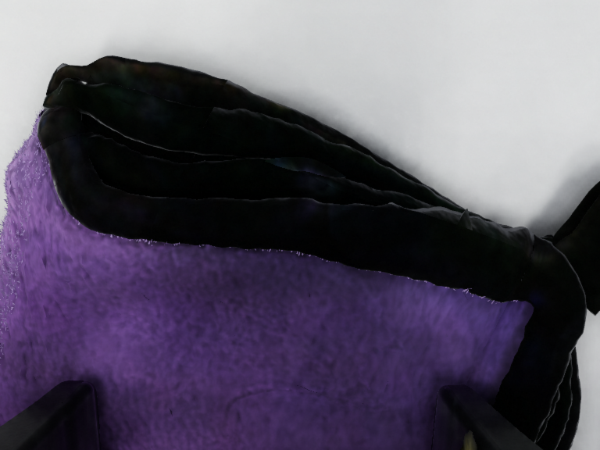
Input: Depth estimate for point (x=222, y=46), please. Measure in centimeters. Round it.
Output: Approx. 12 centimeters
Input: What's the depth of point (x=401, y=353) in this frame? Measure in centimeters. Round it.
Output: Approx. 11 centimeters
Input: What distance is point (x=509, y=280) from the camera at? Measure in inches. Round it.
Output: Approx. 4 inches
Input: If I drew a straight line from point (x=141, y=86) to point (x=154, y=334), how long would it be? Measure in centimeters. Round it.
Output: Approx. 4 centimeters
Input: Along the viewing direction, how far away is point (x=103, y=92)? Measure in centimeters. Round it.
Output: Approx. 10 centimeters
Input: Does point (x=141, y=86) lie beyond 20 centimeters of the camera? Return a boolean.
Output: False
